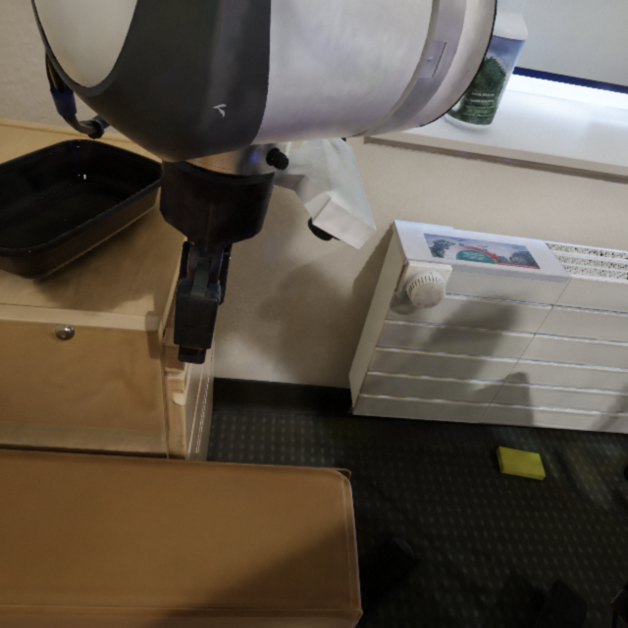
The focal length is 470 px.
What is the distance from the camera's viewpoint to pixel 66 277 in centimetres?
43.7

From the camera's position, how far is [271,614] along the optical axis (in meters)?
0.297

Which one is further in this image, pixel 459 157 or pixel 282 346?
pixel 282 346

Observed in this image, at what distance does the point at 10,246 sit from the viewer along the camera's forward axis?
1.471 ft

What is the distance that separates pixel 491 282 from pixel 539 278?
0.084m

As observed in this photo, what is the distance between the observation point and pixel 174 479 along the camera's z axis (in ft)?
1.135

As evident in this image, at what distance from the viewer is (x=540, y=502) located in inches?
46.35

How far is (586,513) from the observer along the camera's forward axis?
1.175 meters

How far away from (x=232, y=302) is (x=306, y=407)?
1.319ft

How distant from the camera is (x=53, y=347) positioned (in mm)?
409

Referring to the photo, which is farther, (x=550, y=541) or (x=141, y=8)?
(x=550, y=541)

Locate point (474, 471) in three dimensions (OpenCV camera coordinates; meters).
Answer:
(0.417, 0.409, 1.216)

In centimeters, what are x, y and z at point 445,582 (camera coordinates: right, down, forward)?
(28.1, 57.2, 99.7)

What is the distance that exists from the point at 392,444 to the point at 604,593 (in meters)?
0.550

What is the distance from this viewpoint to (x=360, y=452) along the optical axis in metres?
1.204

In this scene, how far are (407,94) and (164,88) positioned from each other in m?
0.101

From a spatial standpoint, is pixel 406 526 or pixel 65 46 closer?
pixel 65 46
